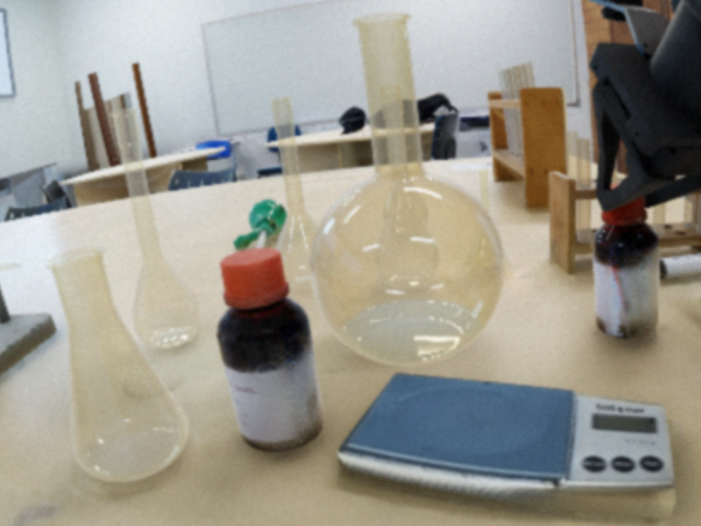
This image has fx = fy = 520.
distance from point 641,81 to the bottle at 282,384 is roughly 23 centimetres
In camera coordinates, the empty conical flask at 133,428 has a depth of 22 centimetres.
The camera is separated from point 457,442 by 22 centimetres.
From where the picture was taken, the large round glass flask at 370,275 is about 28 centimetres away.
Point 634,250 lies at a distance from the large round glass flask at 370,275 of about 17 centimetres.
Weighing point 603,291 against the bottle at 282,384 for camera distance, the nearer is the bottle at 282,384.
